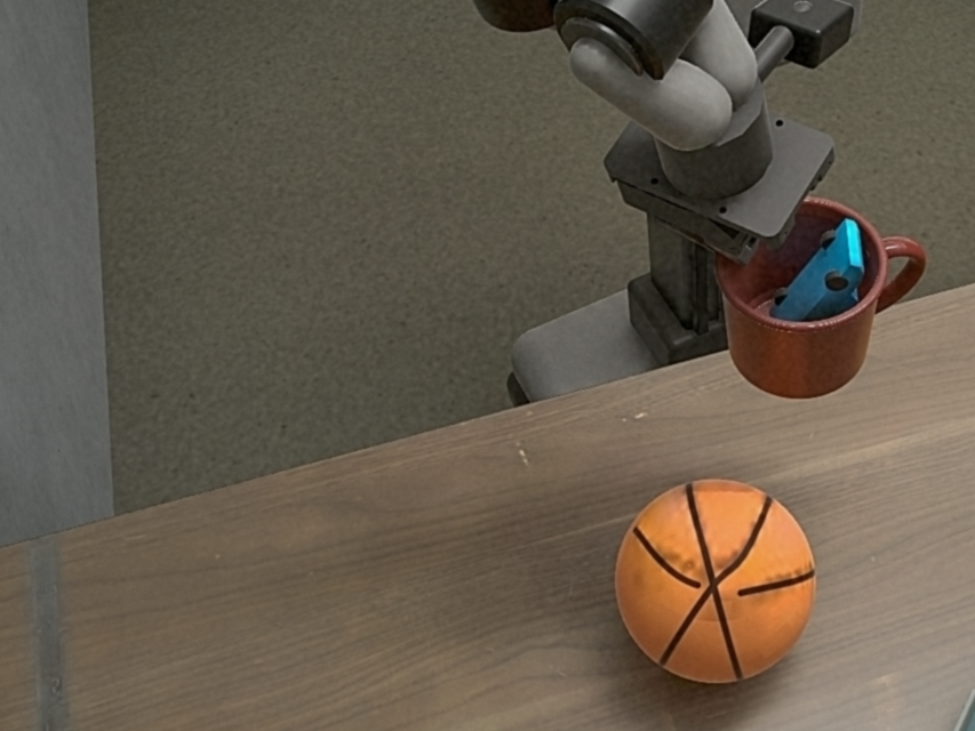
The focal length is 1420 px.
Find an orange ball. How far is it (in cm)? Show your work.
Position in the image: (679, 602)
Opposite edges: (715, 479), (715, 682)
Size in pixels = 682 - 479 = 203 px
Real size ≈ 11.4 cm
Distance = focal length * real size / size in pixels = 1420 * 11.4 / 203 = 79.7 cm
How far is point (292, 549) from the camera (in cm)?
92.9
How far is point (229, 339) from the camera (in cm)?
216.0
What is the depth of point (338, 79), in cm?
251.9
